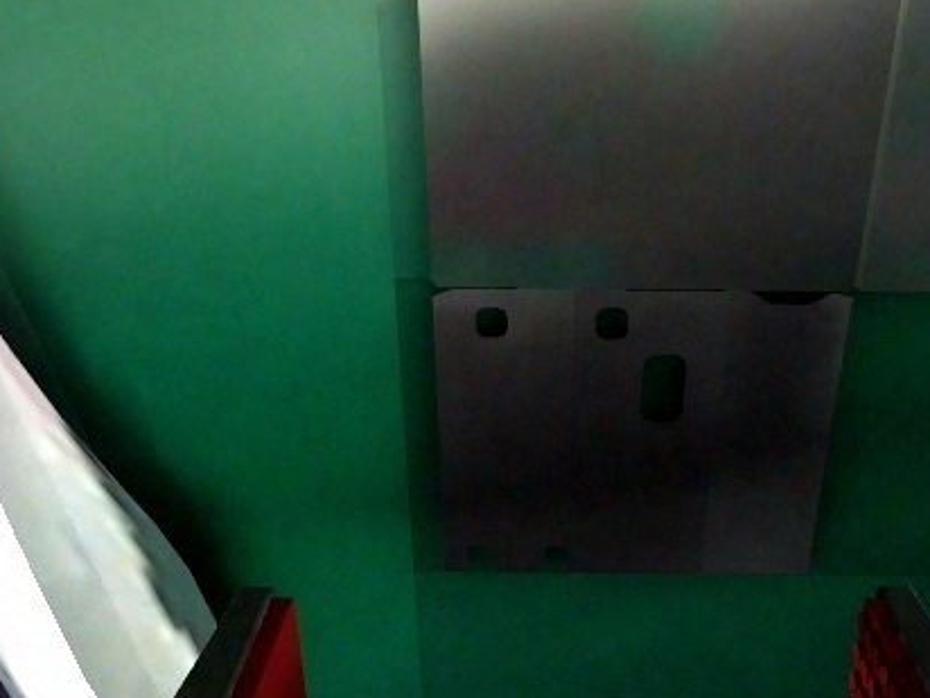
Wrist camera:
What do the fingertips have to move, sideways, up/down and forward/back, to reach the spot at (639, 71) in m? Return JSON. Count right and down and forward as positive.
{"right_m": 0.010, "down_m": -0.077, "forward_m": 0.029}

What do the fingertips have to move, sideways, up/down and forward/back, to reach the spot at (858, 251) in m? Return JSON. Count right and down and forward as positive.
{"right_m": 0.047, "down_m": -0.049, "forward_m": 0.031}

